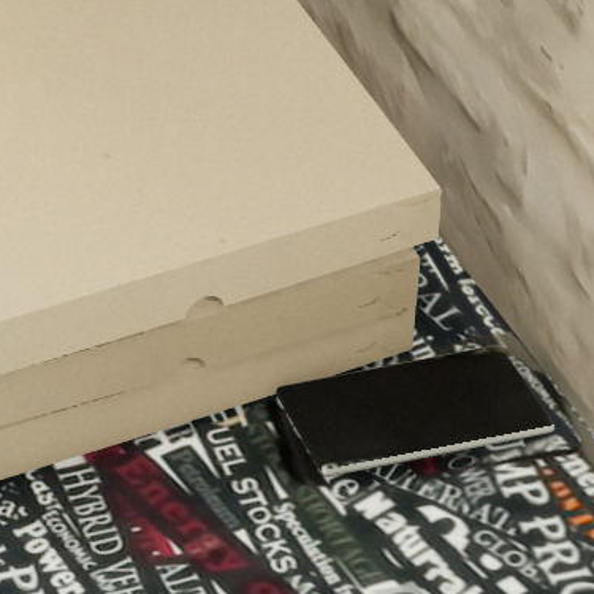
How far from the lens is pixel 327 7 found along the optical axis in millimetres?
2619

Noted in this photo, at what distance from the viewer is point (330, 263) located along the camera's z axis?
2364 mm

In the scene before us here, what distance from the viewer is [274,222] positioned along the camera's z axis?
2336mm

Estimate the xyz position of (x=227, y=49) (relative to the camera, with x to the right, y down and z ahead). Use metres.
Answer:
(-0.046, -0.163, 2.453)

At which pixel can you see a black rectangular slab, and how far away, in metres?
[331,406], 2.405 metres

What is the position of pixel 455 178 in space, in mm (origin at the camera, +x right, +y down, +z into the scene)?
(107, -80, 2507)

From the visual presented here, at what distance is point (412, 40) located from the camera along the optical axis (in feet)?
8.228

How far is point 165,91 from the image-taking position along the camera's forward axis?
241.9 centimetres

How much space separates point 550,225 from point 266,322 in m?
0.195

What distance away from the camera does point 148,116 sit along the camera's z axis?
240.0cm

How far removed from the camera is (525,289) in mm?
2457

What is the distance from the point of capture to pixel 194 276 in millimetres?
2313

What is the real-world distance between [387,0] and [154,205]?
0.917ft

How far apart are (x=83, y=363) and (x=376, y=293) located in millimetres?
206

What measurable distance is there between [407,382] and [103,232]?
240 millimetres

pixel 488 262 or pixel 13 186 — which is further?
pixel 488 262
